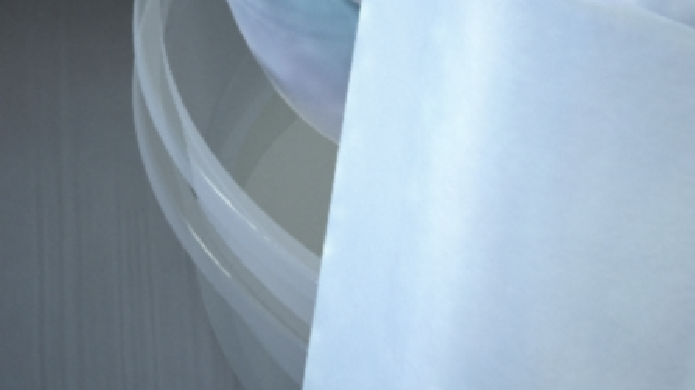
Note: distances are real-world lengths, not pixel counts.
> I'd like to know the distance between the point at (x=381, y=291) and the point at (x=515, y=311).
~4.3 centimetres
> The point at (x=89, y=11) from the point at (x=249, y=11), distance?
~17.3 centimetres
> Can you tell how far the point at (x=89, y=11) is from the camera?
It's roughly 106.2 centimetres from the lens.
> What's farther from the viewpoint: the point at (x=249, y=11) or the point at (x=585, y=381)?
It would be the point at (x=249, y=11).
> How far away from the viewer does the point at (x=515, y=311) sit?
68.1 centimetres, roughly.
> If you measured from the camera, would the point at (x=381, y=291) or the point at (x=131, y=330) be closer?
It looks like the point at (x=381, y=291) is nearer.
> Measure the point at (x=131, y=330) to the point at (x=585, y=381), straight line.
My estimate is 30.3 centimetres.
